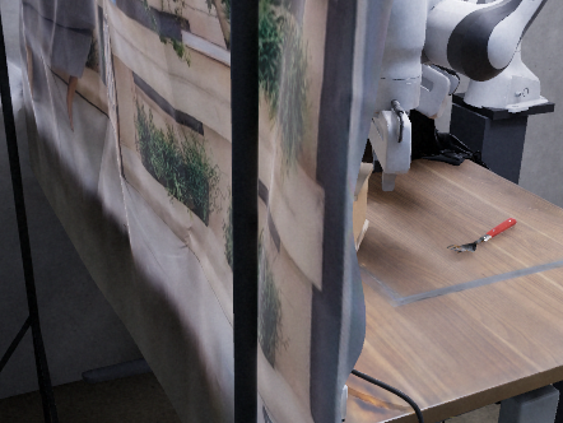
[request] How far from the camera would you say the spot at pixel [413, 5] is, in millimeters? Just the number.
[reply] 1078
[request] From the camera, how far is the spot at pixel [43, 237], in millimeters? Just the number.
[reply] 2215
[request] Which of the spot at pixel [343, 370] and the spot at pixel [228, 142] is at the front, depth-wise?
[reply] spot at pixel [343, 370]
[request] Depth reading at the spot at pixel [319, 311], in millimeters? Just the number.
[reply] 592
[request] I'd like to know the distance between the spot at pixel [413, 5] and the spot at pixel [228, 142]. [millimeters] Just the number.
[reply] 384
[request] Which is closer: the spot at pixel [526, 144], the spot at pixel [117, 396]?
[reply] spot at pixel [117, 396]
